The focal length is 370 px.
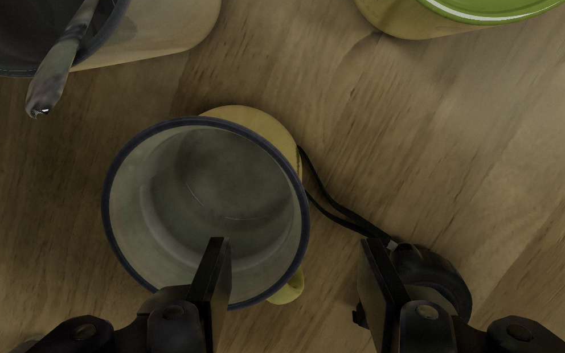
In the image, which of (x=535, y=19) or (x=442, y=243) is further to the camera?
(x=442, y=243)

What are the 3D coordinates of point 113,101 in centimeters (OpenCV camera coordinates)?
(-11.0, -4.9, 24.2)

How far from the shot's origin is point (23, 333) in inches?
12.20

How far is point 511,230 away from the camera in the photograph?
0.249 metres

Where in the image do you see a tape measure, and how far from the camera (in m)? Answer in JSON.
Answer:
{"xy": [416, 274], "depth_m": 0.228}

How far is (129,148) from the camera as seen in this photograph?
15.9 cm

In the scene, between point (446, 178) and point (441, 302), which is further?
point (446, 178)

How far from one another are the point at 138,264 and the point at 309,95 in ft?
0.451

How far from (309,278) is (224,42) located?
6.78 inches

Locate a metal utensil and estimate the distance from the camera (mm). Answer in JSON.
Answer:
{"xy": [54, 62], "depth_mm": 97}

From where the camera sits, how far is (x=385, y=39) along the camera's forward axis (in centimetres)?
21.8

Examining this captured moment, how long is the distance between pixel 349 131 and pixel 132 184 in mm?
133

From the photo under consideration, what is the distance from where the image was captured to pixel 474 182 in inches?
9.46

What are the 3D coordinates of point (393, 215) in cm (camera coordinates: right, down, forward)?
(7.5, 2.6, 25.2)

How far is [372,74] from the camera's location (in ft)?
0.736

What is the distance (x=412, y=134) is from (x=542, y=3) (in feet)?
0.381

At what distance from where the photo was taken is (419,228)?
0.253m

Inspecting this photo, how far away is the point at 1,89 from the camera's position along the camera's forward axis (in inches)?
9.67

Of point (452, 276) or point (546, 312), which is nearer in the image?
point (452, 276)
